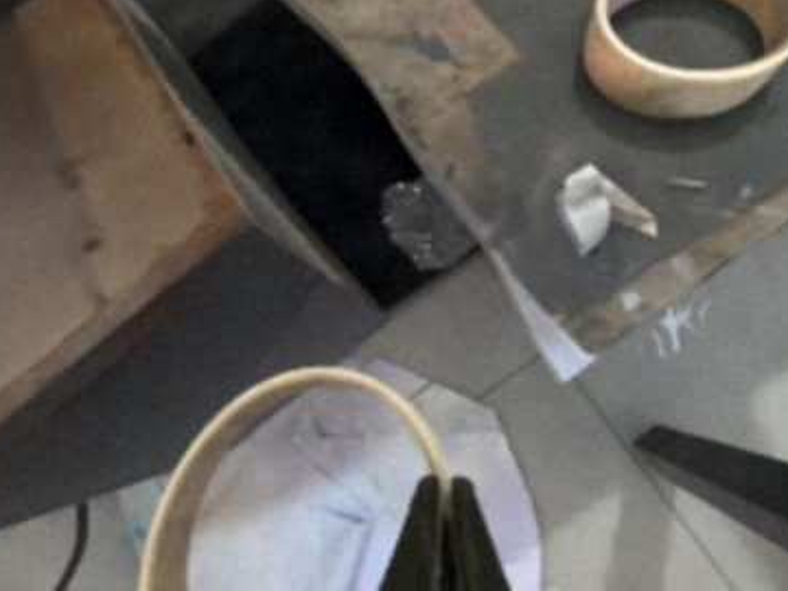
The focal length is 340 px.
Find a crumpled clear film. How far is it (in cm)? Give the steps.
Position in the image: (430, 230)
Edges: (396, 183), (461, 255)
Apparent span = sqrt((461 - 396)^2 + (255 - 183)^2) = 97 px
Physical span: about 5.2 cm
Distance = focal length * physical span / apparent span = 340 * 5.2 / 97 = 18.2 cm
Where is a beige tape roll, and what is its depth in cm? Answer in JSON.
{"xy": [176, 524], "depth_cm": 10.1}
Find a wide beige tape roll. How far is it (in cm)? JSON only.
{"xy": [657, 88], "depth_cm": 15.9}
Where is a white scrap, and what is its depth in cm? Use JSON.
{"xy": [583, 193], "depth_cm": 16.0}
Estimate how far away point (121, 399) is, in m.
0.253
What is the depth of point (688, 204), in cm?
15.9
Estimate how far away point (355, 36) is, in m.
0.227
